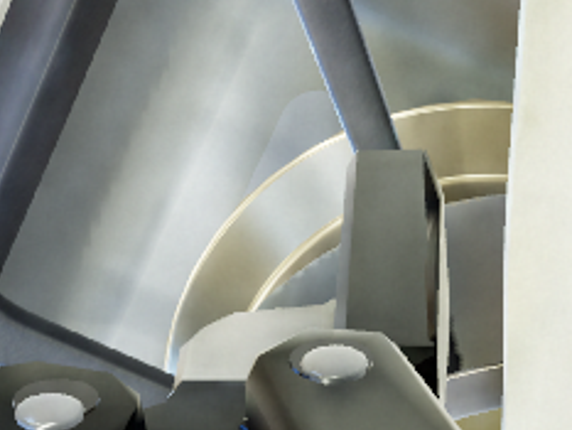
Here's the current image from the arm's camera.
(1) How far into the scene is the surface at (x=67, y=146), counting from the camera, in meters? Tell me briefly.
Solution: I'd say 0.417 m.
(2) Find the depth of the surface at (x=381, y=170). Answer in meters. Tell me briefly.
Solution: The depth is 0.161 m.
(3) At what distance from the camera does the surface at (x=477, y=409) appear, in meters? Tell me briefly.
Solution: Estimated at 0.278 m.
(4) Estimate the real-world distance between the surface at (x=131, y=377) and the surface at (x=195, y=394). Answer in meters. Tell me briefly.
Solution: 0.258 m
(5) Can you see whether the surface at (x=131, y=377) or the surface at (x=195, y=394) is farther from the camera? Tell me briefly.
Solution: the surface at (x=131, y=377)
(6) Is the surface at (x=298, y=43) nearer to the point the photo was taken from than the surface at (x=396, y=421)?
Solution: no
